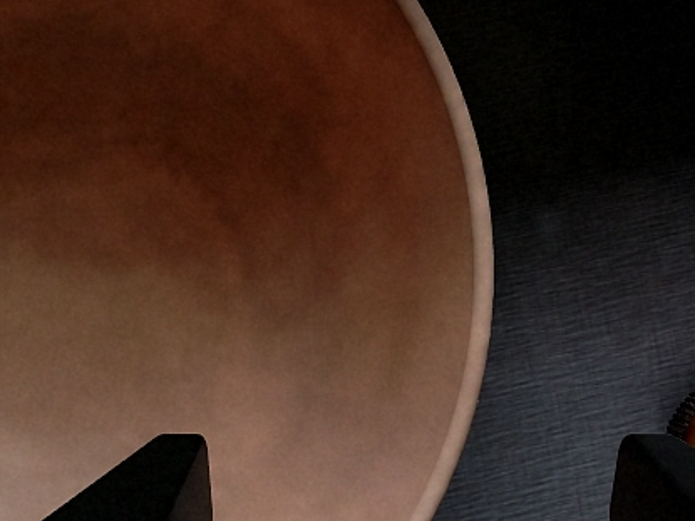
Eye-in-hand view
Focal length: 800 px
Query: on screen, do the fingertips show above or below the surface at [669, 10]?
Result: below
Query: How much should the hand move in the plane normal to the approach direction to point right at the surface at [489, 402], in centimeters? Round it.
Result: 3 right, then 5 down
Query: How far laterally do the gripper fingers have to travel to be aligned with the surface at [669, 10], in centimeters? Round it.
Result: 7 right
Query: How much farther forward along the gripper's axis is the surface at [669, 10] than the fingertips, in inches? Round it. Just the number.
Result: 6
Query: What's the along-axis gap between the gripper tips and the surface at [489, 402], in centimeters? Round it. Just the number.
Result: 10
